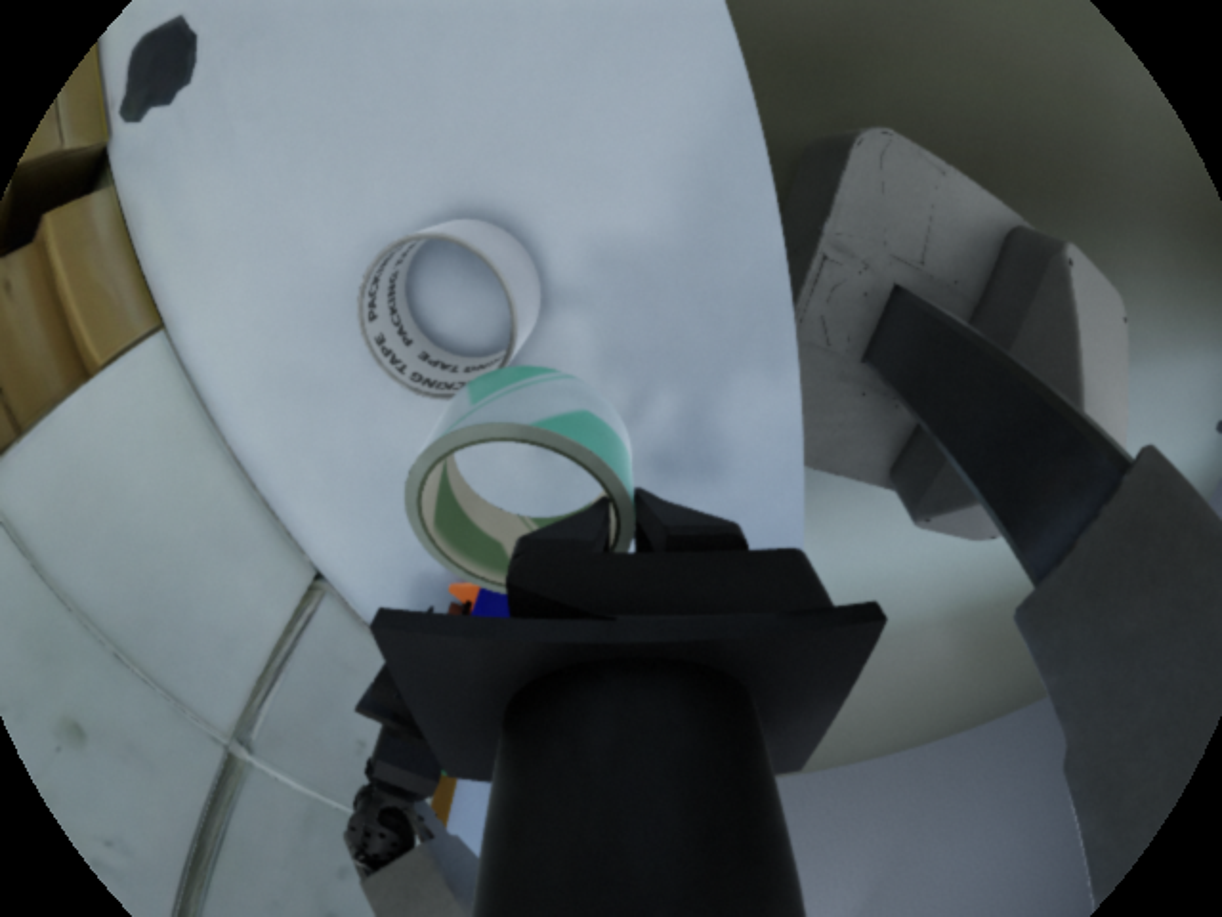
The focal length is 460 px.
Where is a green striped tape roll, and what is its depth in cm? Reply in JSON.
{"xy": [527, 405], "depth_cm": 15.5}
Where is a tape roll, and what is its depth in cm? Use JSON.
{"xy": [401, 354], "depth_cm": 22.0}
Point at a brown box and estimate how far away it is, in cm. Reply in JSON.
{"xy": [121, 319], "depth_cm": 19.7}
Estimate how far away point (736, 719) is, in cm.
7.0
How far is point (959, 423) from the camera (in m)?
0.353
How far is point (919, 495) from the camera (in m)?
0.568
